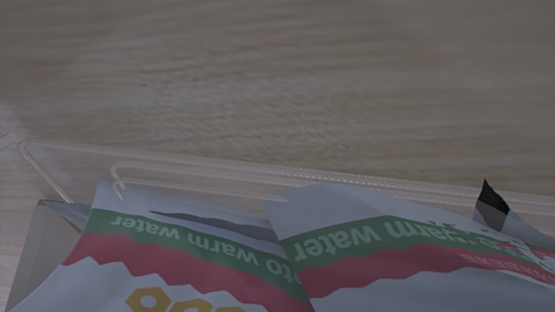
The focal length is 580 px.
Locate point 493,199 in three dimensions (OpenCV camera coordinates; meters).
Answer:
(0.025, 0.005, 0.068)

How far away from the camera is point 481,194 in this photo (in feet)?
0.23

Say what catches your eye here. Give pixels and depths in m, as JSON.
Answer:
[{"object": "sachet", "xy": [489, 199], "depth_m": 0.069}]

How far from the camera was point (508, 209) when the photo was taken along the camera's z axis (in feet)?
0.22

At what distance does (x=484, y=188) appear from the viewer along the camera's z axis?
0.227 ft

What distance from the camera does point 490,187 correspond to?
0.224ft

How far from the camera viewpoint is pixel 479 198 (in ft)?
0.23

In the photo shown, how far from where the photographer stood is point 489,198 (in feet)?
0.23

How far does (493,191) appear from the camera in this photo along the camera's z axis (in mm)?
68

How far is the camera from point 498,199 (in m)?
0.07

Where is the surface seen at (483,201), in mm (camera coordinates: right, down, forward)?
(24, 5, 69)
